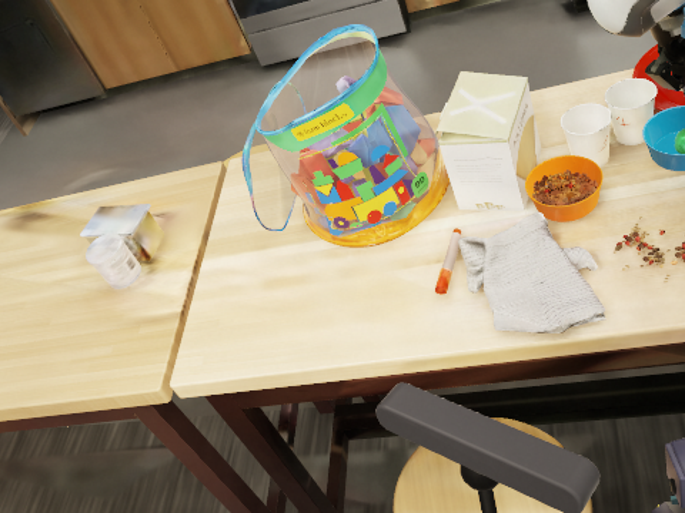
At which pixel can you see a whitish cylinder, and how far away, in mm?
(123, 267), 1467 mm

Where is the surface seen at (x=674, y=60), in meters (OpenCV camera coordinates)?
(0.474, -0.281, 1.112)

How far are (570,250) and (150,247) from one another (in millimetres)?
812

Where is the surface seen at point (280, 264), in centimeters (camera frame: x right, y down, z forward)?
(-11.4, 1.4, 139.4)

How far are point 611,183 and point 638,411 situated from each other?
2.262ft

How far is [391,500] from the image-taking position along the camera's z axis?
2.075 meters

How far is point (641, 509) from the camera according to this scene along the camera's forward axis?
6.120ft

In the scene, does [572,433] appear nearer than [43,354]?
No

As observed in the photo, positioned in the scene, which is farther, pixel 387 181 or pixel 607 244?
pixel 387 181

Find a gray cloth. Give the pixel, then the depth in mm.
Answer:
(518,275), 1173 mm

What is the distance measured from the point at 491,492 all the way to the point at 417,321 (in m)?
0.610

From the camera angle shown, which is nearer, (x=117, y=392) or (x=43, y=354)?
(x=117, y=392)

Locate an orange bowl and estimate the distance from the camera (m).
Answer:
(557, 215), 1.229 m

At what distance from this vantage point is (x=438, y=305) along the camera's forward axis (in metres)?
1.211

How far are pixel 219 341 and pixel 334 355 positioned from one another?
0.743ft

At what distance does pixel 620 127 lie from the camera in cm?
128.7

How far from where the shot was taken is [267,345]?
1271 mm

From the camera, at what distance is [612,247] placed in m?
1.179

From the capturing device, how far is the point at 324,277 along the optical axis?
4.380ft

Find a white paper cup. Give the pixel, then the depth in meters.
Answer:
[622, 106], 1.320 meters

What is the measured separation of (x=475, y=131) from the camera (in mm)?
1201
